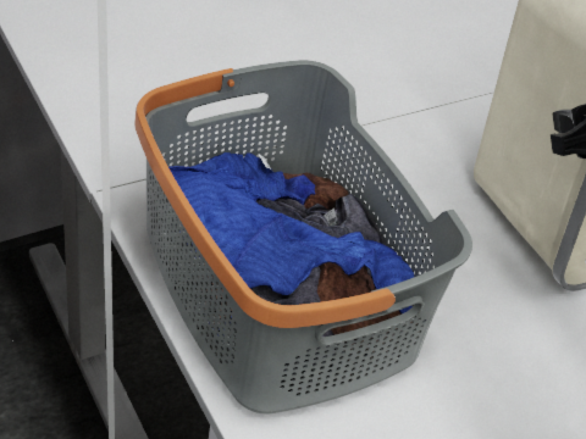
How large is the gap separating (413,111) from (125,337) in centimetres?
87.0

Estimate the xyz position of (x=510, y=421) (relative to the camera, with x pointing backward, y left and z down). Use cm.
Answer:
(-110.0, -24.3, 22.5)

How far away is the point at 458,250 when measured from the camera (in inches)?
40.33

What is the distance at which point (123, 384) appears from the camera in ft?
6.41

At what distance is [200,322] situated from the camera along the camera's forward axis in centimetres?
106.8

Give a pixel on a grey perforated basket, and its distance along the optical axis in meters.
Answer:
(256, 351), 0.974 meters

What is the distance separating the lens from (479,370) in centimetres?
114.6

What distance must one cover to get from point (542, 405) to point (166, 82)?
711 mm

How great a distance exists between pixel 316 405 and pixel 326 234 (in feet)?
0.66

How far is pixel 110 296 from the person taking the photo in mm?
1136

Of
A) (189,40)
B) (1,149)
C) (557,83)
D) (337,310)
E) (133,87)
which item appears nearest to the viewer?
(337,310)

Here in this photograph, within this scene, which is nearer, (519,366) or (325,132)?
(519,366)

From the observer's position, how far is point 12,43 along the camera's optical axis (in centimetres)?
147.4

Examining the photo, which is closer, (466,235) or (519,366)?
(466,235)

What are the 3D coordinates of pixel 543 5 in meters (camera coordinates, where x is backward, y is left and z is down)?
(-1.157, -0.292, -0.250)

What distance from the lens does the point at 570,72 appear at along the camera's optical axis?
3.701ft

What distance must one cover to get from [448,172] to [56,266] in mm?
1040

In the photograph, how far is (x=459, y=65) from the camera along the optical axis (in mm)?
1587
